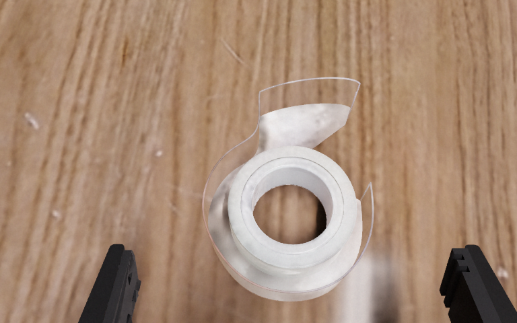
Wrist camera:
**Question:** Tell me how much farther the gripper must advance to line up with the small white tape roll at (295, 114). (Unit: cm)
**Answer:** 8.8

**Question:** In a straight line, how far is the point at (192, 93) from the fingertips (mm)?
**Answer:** 105

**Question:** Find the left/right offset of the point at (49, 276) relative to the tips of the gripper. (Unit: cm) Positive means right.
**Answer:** -8.5

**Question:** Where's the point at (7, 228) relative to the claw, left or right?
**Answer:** left

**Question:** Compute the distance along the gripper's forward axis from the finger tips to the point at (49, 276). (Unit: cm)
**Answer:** 3.3

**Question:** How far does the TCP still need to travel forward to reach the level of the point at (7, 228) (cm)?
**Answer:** 4.8

